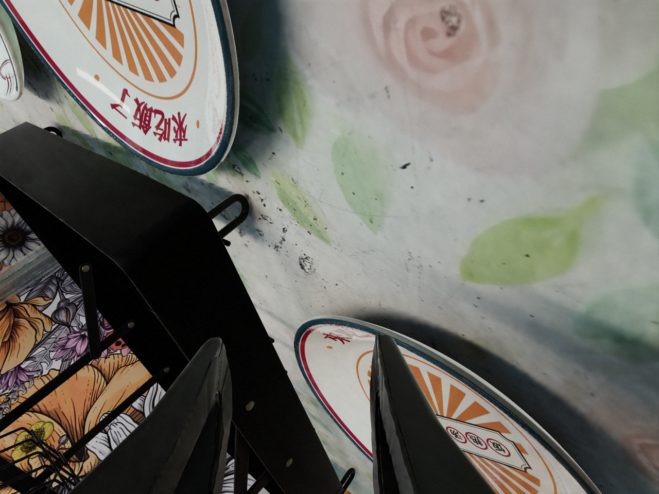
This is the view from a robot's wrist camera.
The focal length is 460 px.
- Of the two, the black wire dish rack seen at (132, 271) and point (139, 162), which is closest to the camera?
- The black wire dish rack seen at (132, 271).
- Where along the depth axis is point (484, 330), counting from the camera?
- 7.6 inches.
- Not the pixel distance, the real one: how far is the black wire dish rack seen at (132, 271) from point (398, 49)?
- 6.2 inches.
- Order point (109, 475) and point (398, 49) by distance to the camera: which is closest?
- Point (109, 475).
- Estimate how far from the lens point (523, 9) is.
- 4.2 inches.
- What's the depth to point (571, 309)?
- 6.1 inches.
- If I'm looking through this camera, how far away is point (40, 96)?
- 15.8 inches.
